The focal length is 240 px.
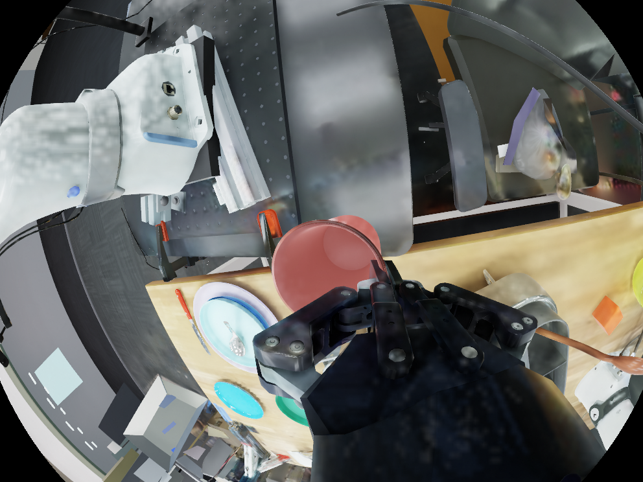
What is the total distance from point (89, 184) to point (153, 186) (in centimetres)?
9.5

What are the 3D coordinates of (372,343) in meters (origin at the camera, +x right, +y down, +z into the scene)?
(0.019, 0.038, 0.082)

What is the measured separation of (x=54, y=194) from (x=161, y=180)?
0.440 ft

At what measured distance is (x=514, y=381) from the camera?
31 mm

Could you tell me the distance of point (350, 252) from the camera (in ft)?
0.76

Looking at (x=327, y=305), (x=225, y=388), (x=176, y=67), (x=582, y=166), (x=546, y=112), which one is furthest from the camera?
(x=225, y=388)

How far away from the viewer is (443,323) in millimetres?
81

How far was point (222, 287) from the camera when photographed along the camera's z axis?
0.47 metres

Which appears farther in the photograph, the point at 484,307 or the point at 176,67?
the point at 176,67

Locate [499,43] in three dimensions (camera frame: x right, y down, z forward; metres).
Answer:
(0.425, -0.477, 0.327)

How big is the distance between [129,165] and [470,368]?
29.6 cm

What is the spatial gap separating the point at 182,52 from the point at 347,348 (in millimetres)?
374

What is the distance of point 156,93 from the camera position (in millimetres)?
188

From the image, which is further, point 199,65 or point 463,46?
point 463,46

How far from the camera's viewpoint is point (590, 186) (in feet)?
1.17

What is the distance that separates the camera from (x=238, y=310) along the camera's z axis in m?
0.45

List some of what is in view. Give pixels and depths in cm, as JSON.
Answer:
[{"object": "brown wooden spoon", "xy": [551, 333], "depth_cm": 17.7}, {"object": "blue plate", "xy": [225, 390], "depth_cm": 60.6}]

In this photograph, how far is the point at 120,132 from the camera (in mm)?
158
